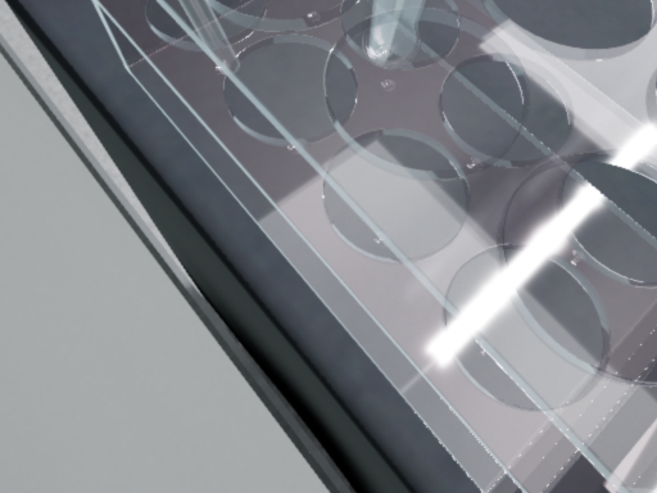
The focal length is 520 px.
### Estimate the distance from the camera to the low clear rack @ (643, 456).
5.7 centimeters

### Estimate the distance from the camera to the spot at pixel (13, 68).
106.8 centimeters

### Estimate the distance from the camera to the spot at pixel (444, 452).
12.2 centimeters

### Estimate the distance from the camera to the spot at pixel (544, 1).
17.5 centimeters

